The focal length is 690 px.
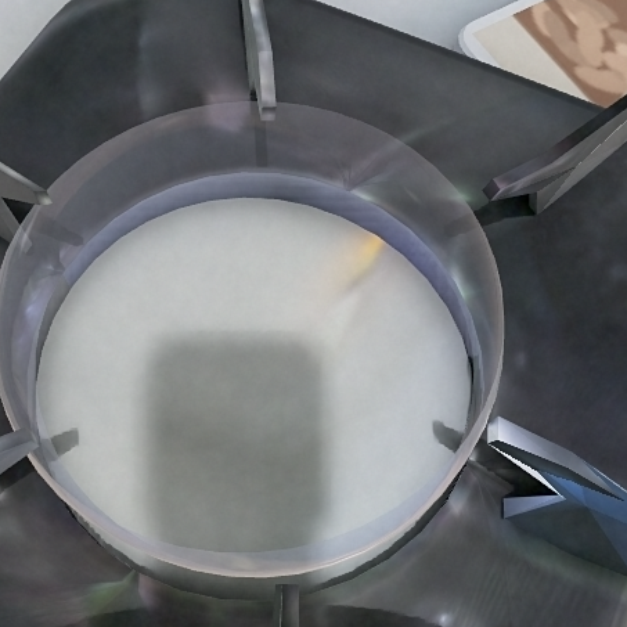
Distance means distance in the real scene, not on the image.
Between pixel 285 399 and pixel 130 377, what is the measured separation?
4.7cm

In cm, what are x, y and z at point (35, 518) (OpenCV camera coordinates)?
(-7.4, 5.4, 17.3)

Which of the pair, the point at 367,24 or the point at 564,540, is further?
the point at 367,24

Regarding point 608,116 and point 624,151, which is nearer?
point 608,116

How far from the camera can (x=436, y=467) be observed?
0.20 meters

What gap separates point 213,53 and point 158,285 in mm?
80

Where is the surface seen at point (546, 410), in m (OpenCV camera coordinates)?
(0.063, 0.027, 0.194)

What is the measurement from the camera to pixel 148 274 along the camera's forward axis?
0.22m

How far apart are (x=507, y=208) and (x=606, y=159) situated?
0.099 ft

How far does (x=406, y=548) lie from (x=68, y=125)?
164 mm

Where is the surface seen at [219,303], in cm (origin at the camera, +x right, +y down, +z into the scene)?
(-3.0, -0.3, 21.5)

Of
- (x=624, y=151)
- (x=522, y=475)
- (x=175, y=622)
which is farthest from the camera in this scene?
(x=624, y=151)

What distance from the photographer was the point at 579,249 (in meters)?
0.21

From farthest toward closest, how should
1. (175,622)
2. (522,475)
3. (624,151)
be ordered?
(624,151) > (522,475) > (175,622)

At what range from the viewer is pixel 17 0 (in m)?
0.26

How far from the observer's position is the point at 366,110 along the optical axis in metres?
0.23

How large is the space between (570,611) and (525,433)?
0.05 meters

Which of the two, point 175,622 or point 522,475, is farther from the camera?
point 522,475

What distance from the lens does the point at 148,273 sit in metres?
0.22

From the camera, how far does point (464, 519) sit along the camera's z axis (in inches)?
7.16

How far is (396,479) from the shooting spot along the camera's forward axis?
0.20 m

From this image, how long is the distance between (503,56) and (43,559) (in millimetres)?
219

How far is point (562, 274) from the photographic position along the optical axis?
210 mm
